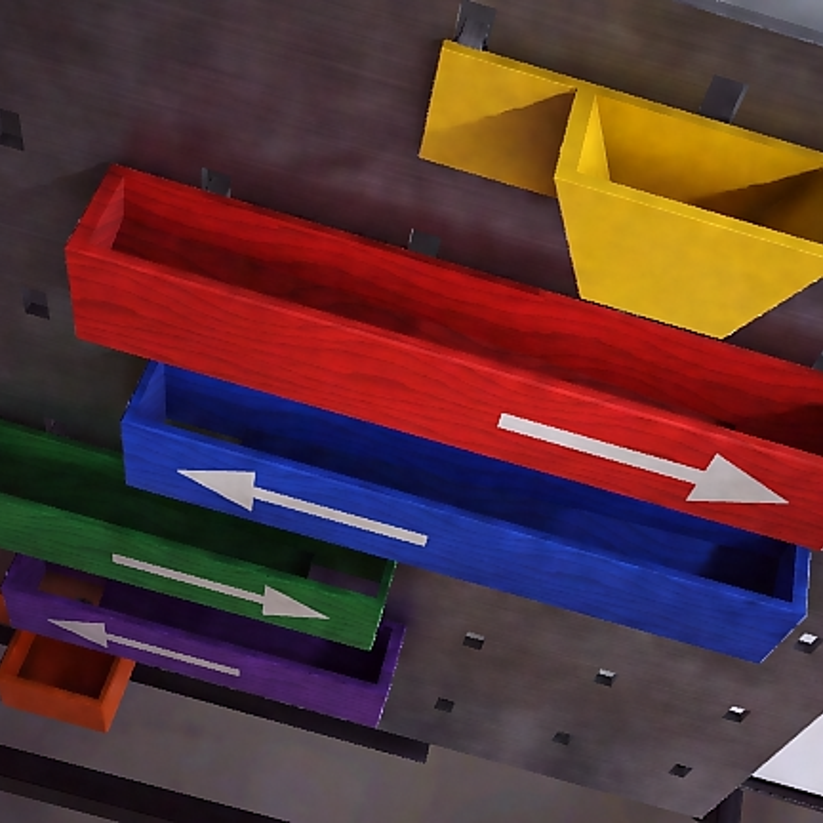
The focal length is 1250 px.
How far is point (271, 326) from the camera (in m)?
0.280
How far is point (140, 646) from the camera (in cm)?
44.6
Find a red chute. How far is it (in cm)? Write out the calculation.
Position in the image: (702, 414)
Opposite edges: (449, 445), (498, 276)
Apparent span = sqrt((498 - 449)^2 + (445 - 276)^2) = 176 px
Actual span: about 4.3 cm
Distance = focal length * actual span / apparent span = 1250 * 4.3 / 176 = 30.5 cm
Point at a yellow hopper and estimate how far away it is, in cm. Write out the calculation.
Position in the image: (688, 210)
Opposite edges: (653, 319), (713, 120)
Apparent span = sqrt((713 - 653)^2 + (319 - 120)^2) = 208 px
Actual span: about 4.0 cm
Distance = focal length * actual span / apparent span = 1250 * 4.0 / 208 = 24.0 cm
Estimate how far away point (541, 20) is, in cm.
23.5
